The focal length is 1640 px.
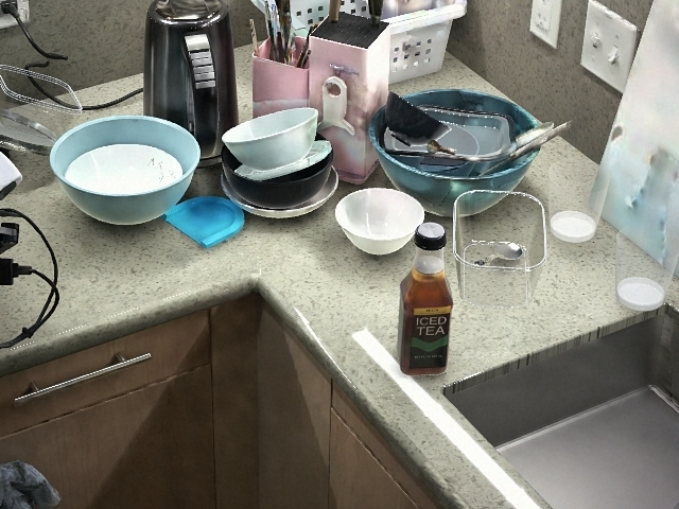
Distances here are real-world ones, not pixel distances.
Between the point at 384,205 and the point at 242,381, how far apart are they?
34.7 centimetres

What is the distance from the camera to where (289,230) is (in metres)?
2.43

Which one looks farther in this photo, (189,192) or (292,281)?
(189,192)

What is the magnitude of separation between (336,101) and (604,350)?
0.55 m

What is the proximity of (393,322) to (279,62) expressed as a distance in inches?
21.66

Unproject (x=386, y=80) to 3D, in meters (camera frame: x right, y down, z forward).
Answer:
(0.073, -0.269, 2.522)

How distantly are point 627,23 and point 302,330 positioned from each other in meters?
0.67

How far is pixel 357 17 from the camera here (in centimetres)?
248.8

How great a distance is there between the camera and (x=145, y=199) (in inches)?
92.33

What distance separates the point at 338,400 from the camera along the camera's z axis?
2.26m

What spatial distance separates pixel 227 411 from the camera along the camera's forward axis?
2.51 meters

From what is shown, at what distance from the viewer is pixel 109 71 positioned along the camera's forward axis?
276.3 centimetres

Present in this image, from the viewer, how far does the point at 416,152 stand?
2.43 m

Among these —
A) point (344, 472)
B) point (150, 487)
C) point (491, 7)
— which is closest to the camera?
point (344, 472)

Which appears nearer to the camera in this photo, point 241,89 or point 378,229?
point 378,229

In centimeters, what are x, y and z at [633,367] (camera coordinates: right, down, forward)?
(42.4, 16.3, 235.8)

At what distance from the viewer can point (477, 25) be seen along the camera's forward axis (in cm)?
277.7
